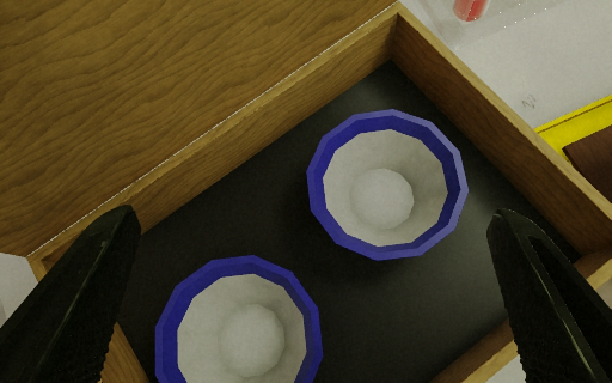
How far is the dish at (371, 202) from where the picture was taken, in centimetres?

About 25.8 cm.

Depth reading at the spot at (563, 49), in centimetres?

About 37.7 cm.

How far is the spot at (248, 48) from me, looking through this camera, in centimetres?

About 20.3 cm.

Report the depth value at the spot at (111, 360). (Unit: centimetres)

About 22.5 cm.

Which is closest to the camera between the spot at (134, 90) and the spot at (575, 226)?

The spot at (134, 90).

Find the depth of the spot at (286, 244). (Unit: centimetres)

About 26.3 cm.

